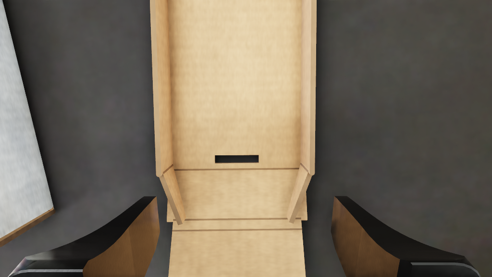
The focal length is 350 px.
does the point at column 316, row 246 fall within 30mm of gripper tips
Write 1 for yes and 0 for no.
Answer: 0
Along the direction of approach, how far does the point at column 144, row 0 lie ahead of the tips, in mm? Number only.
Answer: 61
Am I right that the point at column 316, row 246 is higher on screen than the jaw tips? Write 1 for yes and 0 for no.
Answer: 0
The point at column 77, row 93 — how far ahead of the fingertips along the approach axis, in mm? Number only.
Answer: 48
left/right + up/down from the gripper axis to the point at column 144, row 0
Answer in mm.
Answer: left 55, up 97
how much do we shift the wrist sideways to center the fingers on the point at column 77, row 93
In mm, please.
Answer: left 95
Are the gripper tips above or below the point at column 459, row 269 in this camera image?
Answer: above
